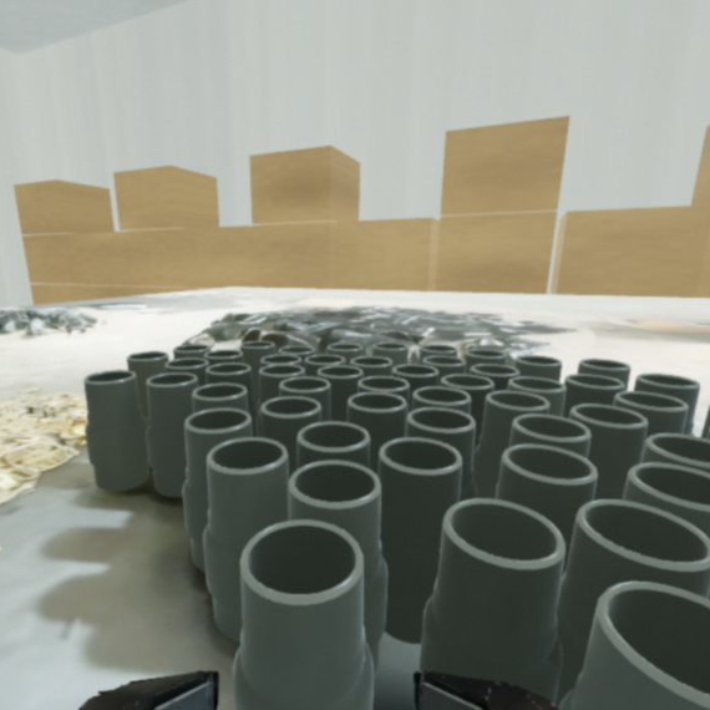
> the camera and point [477, 686] less than 10 cm apart?
[A] Yes
[B] No
A
> Which sits further from the lens, point [275, 701] or point [189, 482]?
[A] point [189, 482]
[B] point [275, 701]
A
> Nearer to camera: point [632, 547], or point [310, 695]?
[A] point [310, 695]
[B] point [632, 547]
A
> i need the depth for point [507, 609]
[A] 2.2 cm
[B] 7.4 cm
[C] 13.6 cm
[D] 4.0 cm
B
> Estimate the distance that separates point [275, 701] and point [189, 482].
[A] 2.5 cm
[B] 4.4 cm
[C] 7.6 cm
C
> How far from the camera would you say point [310, 502] is?
[A] 5.2 cm
[B] 8.8 cm
B
> How far are point [310, 502] and point [310, 695] from each other?
[A] 0.7 cm
[B] 3.3 cm
[C] 1.5 cm
B
